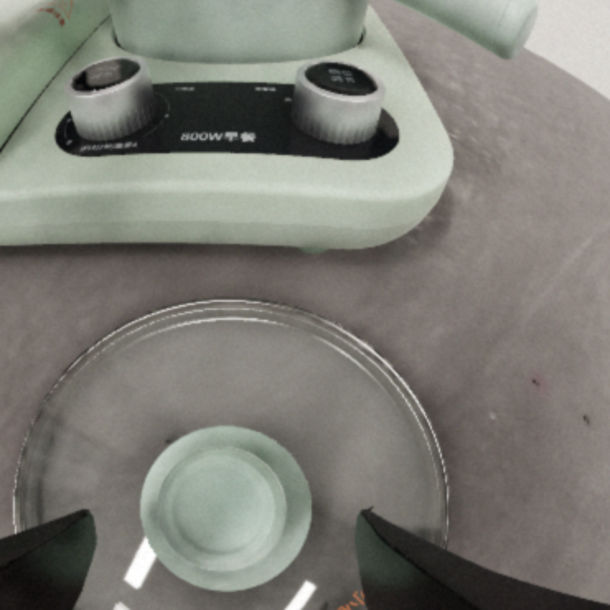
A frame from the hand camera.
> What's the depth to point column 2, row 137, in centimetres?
11.4
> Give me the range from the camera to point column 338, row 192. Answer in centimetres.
12.1
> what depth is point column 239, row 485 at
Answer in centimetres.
8.0
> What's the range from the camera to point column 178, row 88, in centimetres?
14.3
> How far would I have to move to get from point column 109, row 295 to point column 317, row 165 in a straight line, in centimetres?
10.2
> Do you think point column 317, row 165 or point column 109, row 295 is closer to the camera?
point column 317, row 165
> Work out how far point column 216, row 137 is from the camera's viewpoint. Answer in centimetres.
12.7
